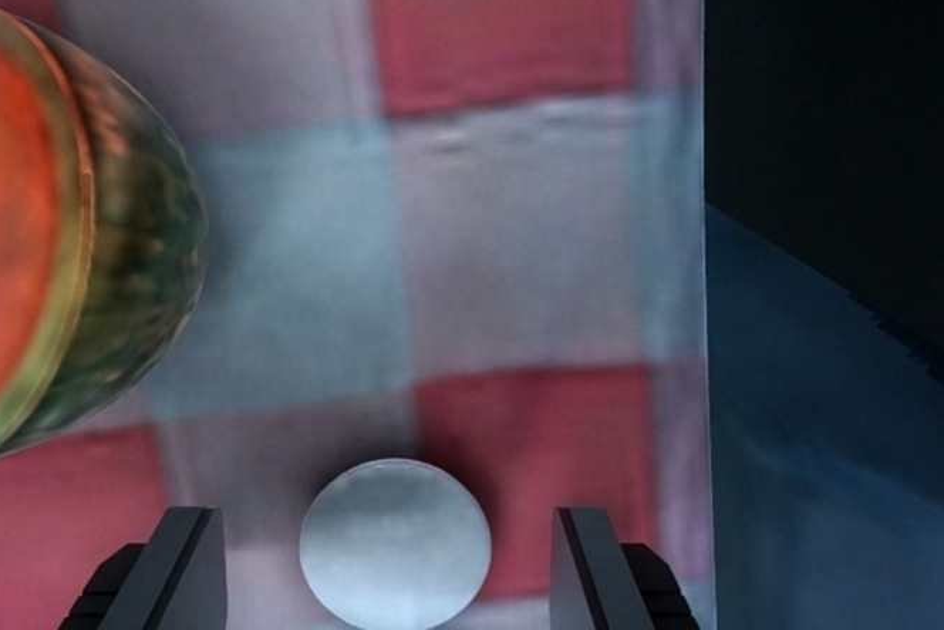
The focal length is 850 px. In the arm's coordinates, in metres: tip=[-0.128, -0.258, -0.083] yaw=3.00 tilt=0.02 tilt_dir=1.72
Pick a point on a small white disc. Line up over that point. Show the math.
Small white disc: pixel (373, 516)
Spot straight below the gripper: (387, 549)
Offset right in the image ≈ -0.002 m
Offset up in the image ≈ 0.005 m
Image right, in the arm's axes = (cos(yaw), sin(yaw)) = (cos(3.00), sin(3.00)) = (-0.990, 0.141)
Image up, in the arm's axes = (-sin(yaw), cos(yaw)) = (-0.141, -0.990)
Move = offset right × image right + offset up × image up = -0.002 × (-0.990, 0.141) + 0.005 × (-0.141, -0.990) = (0.001, -0.005) m
Target = tip + move = (-0.128, -0.258) + (0.001, -0.005) = (-0.127, -0.263) m
Length of the move = √(0.001² + (-0.005)²) = 0.005 m
Lined up before the move (within 0.02 m)? 0.005 < 0.02, so yes
